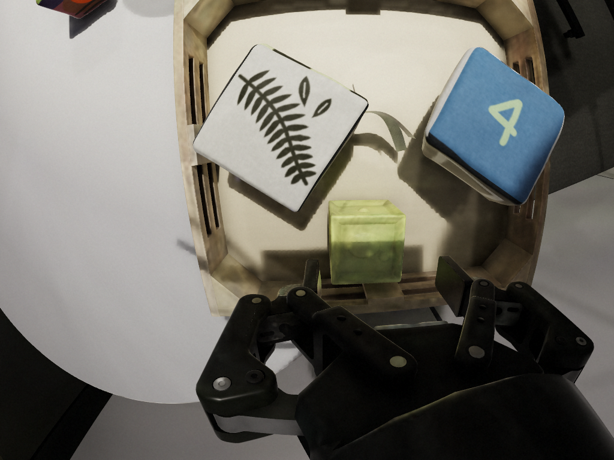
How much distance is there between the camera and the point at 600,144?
827 millimetres

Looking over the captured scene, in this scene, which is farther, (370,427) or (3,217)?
(3,217)

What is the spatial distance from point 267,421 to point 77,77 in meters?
0.372

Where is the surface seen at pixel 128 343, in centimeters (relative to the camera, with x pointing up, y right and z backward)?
(-16.1, -25.3, -31.6)

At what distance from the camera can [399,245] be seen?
0.634ft

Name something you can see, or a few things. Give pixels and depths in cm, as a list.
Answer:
- fern-print cube (294, 105): 14.2 cm
- blue patterned cube (507, 139): 13.1 cm
- light green block (354, 226): 19.3 cm

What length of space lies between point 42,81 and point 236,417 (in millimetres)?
432

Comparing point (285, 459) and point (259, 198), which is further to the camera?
point (285, 459)

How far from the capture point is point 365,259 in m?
0.201

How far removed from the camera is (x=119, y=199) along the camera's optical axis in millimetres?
252

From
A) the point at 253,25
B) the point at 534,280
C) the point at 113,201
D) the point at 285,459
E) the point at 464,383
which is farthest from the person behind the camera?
the point at 534,280

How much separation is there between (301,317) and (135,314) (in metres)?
0.297

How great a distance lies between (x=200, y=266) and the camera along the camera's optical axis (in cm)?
21.0

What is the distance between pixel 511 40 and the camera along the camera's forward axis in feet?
0.549

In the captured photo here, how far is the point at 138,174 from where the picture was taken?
243 millimetres

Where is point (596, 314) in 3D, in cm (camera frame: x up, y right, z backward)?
(-18.1, 61.6, -34.2)

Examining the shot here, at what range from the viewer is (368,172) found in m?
0.230

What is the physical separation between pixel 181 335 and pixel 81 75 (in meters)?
0.336
